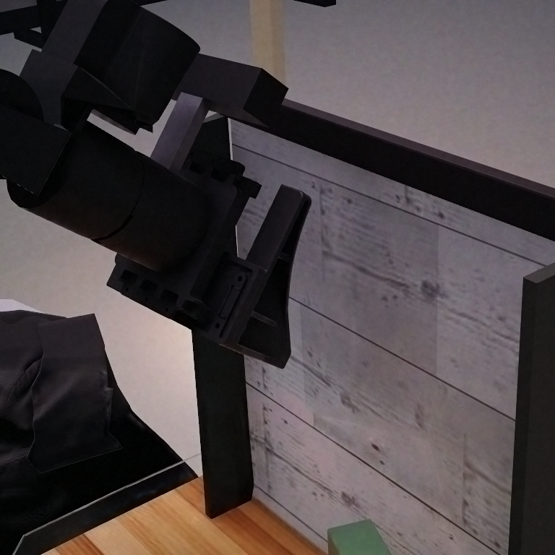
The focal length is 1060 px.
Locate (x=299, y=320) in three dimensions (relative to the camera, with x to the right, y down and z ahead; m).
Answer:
(0.016, 0.032, 0.782)

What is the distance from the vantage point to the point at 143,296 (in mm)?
636

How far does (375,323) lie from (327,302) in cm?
5.1

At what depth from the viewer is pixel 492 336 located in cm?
61.7

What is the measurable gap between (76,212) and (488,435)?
0.285m

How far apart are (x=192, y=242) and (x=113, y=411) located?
0.543 metres

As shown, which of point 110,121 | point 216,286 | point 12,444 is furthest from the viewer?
point 12,444

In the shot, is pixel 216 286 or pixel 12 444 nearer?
pixel 216 286

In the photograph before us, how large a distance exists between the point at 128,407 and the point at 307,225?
18.52 inches

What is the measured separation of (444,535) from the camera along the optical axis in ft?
2.362

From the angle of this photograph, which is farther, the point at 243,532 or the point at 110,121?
the point at 243,532

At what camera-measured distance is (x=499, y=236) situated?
58.6 cm

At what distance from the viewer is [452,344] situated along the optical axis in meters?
0.648

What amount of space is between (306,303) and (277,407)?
12.0 cm

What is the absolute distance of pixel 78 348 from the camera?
1174 mm

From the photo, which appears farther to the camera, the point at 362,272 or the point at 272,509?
the point at 272,509

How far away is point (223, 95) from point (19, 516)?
0.583 m

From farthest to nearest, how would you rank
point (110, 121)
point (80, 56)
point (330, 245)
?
point (330, 245)
point (110, 121)
point (80, 56)

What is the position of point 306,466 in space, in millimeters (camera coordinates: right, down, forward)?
(23, 151, 843)

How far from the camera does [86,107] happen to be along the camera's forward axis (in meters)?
0.540

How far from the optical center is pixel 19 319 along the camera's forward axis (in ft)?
4.314

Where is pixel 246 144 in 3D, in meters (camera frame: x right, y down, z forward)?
(-0.023, -0.096, 0.764)

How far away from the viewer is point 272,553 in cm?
86.9
